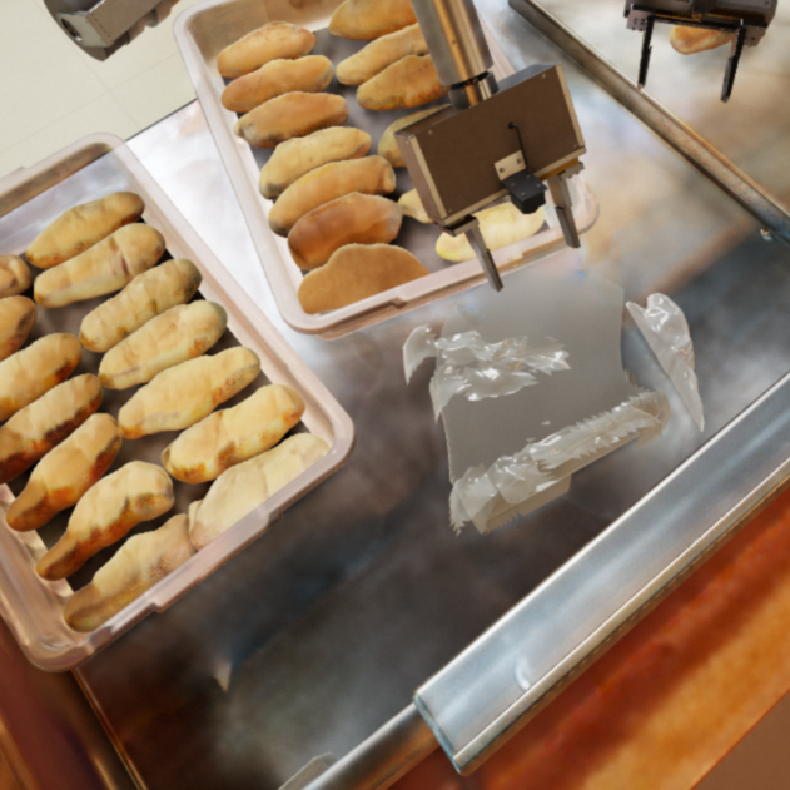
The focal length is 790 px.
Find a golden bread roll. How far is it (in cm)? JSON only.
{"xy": [371, 170], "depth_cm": 92.3}
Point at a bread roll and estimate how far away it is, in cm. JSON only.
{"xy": [87, 530], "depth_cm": 76.2}
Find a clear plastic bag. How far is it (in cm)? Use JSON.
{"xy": [525, 366], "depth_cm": 84.7}
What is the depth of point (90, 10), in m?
0.705
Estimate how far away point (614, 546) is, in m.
0.417
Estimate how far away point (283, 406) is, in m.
0.807
